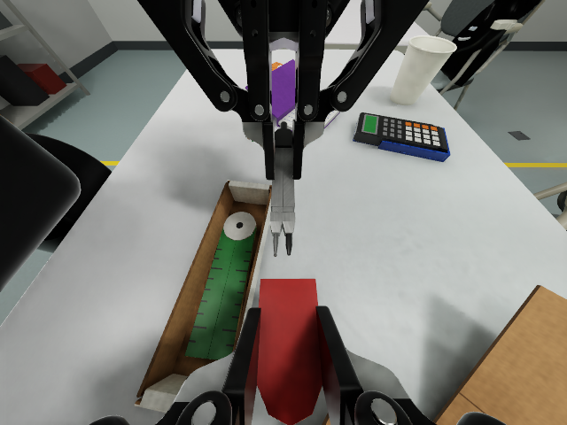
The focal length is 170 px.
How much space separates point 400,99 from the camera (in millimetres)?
346

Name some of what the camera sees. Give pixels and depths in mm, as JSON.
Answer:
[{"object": "point guard", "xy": [281, 336], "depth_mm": 75}, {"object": "cardboard box", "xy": [159, 374], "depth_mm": 127}, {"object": "calculator", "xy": [372, 131], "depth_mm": 279}, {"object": "drawing compass", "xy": [283, 165], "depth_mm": 133}, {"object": "cup", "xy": [418, 53], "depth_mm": 285}, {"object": "ruler", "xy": [220, 344], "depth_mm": 143}]

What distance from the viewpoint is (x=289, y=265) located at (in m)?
0.187

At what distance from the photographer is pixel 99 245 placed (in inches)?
7.83

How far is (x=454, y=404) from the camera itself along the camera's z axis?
4.63 inches

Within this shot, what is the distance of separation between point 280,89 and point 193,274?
1.113ft

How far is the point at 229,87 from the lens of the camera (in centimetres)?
9.2

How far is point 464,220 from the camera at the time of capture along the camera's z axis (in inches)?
8.46

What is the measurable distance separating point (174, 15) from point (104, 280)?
233mm

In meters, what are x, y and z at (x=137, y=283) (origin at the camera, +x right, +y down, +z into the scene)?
(-0.150, 0.073, 0.177)

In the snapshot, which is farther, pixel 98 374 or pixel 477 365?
pixel 98 374

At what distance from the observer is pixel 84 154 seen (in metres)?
0.242

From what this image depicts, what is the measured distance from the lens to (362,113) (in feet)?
1.004

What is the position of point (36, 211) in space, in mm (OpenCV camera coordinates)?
(-244, -1, 171)

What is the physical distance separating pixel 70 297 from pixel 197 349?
14.6 cm

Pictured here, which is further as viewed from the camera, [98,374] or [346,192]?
[346,192]

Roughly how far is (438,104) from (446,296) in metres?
0.390

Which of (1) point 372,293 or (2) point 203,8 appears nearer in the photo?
(2) point 203,8
